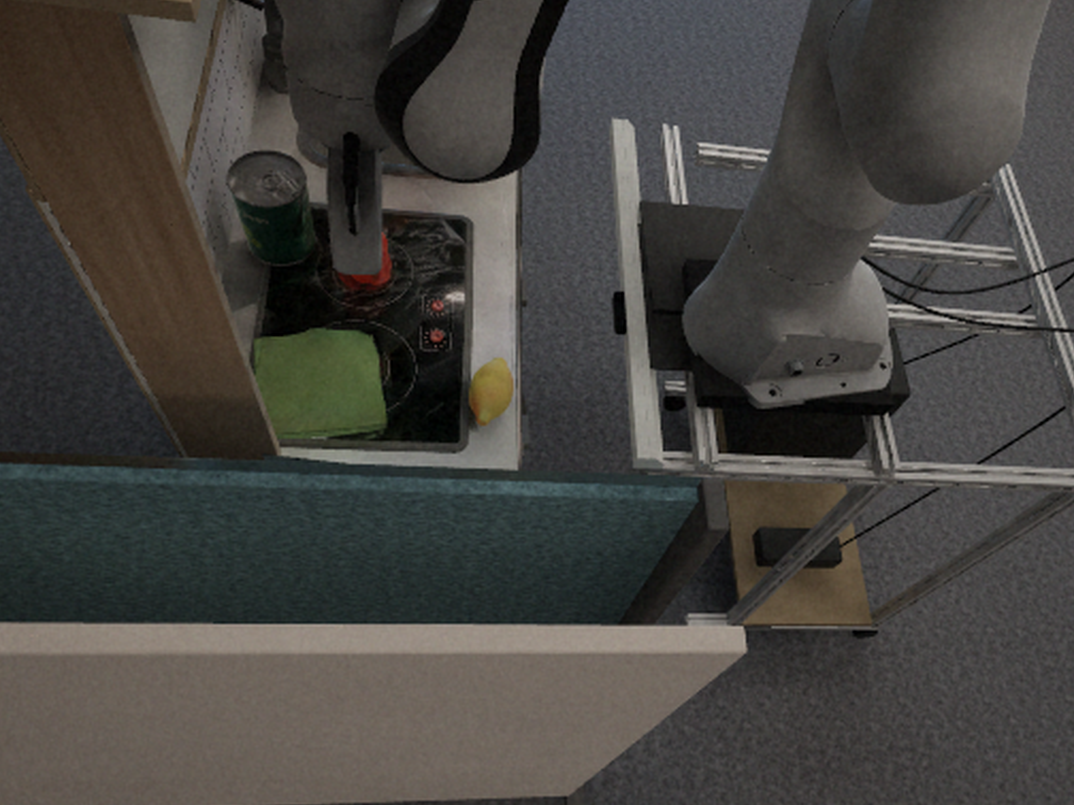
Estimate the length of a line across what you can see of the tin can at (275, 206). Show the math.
Real span: about 6.5 cm
Edge pixels: (239, 219), (308, 196)
Apparent span = sqrt((308 - 239)^2 + (219 - 196)^2) = 73 px
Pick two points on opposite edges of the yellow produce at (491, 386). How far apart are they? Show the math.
Real span: about 5.6 cm
Edge pixels: (491, 359), (491, 419)
Apparent span = 419 - 359 = 60 px
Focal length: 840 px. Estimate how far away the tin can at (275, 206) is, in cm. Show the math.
Distance = focal length * real span / apparent span = 840 * 6.5 / 73 = 74.8 cm
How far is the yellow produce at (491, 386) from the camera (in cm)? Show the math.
Distance = focal length * real span / apparent span = 840 * 5.6 / 60 = 78.4 cm
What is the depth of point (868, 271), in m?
0.822
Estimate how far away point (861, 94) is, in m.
0.525
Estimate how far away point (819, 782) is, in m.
1.331
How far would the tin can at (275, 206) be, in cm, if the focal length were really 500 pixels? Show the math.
Distance = focal length * real span / apparent span = 500 * 6.5 / 73 = 44.5 cm
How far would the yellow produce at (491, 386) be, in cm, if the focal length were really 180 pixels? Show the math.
Distance = focal length * real span / apparent span = 180 * 5.6 / 60 = 16.8 cm
